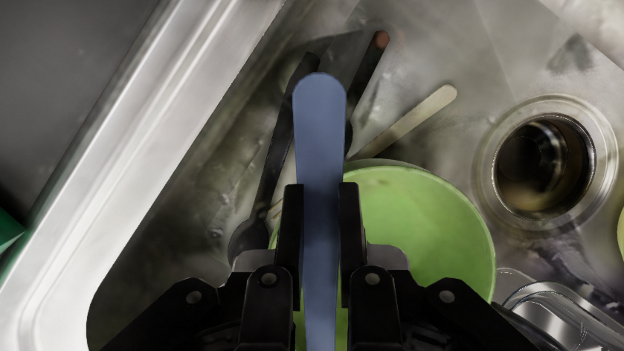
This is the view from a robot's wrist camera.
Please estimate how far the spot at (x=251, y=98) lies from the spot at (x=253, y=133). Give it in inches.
I'd say 1.1 inches.
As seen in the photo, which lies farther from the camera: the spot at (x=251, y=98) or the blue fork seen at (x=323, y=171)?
the spot at (x=251, y=98)
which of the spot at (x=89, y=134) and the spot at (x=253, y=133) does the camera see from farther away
Farther: the spot at (x=253, y=133)
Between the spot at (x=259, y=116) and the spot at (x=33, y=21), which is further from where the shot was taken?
The spot at (x=259, y=116) is deeper.
